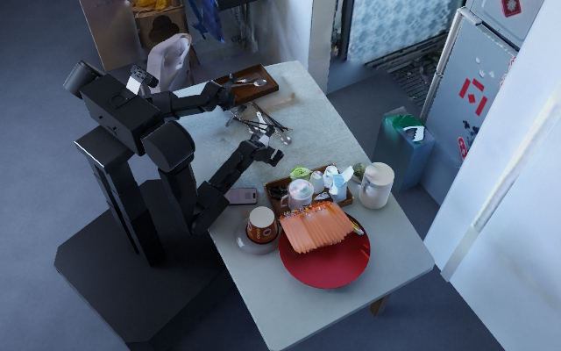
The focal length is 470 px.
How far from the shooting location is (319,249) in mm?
1588

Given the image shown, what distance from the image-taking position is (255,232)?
162.6 centimetres

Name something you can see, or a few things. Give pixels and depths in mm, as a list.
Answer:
- orange package (325,224): 1536 mm
- dark brown wooden tray (240,91): 2161 mm

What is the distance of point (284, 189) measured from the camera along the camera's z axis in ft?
5.983

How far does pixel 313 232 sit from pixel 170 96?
799 millimetres

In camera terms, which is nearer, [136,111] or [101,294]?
[136,111]

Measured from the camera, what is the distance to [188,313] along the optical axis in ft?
6.294

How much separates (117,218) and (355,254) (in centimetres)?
89.5

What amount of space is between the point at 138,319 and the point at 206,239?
425mm

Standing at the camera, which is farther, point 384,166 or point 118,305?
point 118,305

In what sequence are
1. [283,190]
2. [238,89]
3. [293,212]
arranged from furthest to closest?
[238,89] > [283,190] > [293,212]

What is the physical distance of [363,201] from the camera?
177.6 cm

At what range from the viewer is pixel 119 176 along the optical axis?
1.511 m

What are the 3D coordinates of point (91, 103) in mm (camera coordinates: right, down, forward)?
(-577, -221, 1442)

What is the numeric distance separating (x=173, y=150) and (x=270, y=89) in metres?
0.898

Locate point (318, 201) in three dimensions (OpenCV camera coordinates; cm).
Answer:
(14.5, 9.9, 179.9)

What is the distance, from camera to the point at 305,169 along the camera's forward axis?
5.897 feet

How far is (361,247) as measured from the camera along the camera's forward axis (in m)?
1.593
